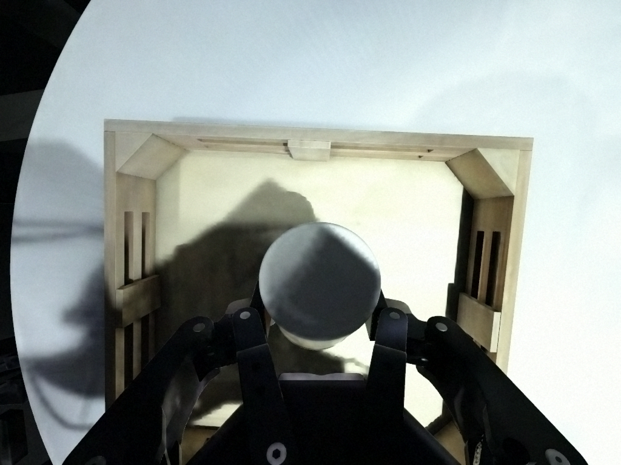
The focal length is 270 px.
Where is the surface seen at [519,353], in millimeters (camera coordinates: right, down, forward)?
(189, 109, 242)

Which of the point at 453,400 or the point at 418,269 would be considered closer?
the point at 453,400

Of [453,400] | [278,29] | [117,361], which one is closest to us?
[453,400]

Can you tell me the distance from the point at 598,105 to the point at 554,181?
7.1cm

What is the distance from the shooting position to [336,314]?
0.365 feet

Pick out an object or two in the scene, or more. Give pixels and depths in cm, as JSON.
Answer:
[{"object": "bottle", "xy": [318, 280], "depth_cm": 11.9}]

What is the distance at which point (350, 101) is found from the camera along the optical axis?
0.23 meters

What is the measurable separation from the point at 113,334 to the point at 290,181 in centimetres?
18.2

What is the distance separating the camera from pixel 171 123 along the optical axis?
0.19 m

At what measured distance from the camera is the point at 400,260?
237 mm

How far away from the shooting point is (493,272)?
20.6cm

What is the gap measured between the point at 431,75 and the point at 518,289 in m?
0.20

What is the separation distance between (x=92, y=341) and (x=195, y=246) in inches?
5.57

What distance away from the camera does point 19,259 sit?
0.26 meters

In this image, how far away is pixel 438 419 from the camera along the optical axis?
24.7 cm

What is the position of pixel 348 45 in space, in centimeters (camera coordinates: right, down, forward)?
(3.2, -16.0, 22.9)

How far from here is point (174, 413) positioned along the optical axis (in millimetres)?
95

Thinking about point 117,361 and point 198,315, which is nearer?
point 117,361
